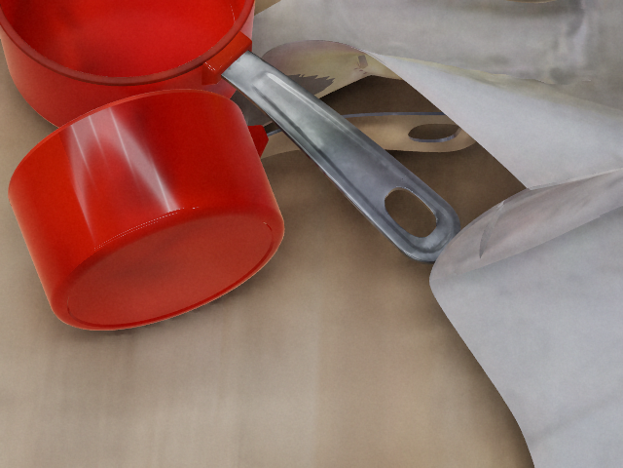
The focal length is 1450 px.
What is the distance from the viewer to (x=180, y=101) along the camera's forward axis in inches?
13.70

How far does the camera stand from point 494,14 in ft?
1.45

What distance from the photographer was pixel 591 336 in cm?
38.5

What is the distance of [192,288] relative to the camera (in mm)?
375

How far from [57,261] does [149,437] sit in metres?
0.06

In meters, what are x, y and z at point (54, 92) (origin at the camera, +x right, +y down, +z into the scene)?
(-0.069, -0.038, 0.390)

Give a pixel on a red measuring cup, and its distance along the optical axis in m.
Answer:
(185,191), 0.336 m

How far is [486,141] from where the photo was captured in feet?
1.16

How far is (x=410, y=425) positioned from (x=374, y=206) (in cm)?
5.8

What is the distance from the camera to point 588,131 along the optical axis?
1.264ft

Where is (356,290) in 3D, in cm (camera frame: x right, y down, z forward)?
(1.2, 1.5, 39.7)

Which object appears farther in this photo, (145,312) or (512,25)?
(512,25)

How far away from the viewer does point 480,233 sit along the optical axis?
37.2cm

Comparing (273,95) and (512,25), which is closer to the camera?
(273,95)

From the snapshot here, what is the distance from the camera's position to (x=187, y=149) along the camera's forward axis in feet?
1.12

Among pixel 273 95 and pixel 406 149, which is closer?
pixel 273 95

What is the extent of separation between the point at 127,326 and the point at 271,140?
0.204 ft

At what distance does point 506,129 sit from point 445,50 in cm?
7.6
